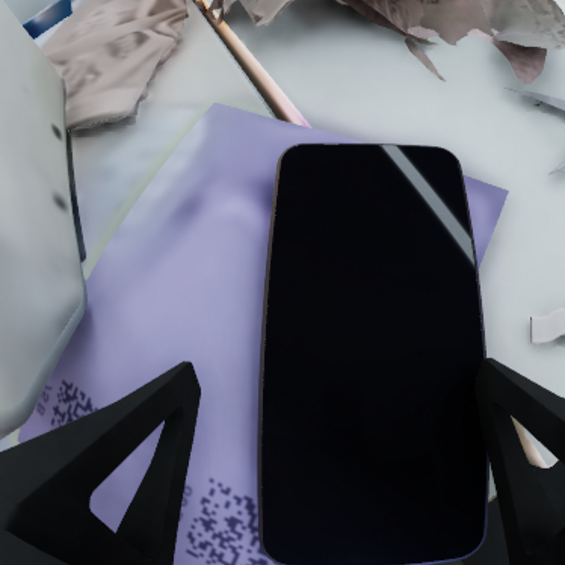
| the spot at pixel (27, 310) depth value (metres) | 0.09 |
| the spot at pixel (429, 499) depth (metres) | 0.09 |
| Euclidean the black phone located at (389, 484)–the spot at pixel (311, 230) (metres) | 0.09 |
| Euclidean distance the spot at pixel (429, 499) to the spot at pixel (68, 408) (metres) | 0.15 |
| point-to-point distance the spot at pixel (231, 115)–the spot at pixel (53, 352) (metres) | 0.14 |
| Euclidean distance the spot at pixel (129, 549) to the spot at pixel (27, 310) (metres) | 0.07 |
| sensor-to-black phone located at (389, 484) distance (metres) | 0.10 |
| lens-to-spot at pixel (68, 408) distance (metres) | 0.13 |
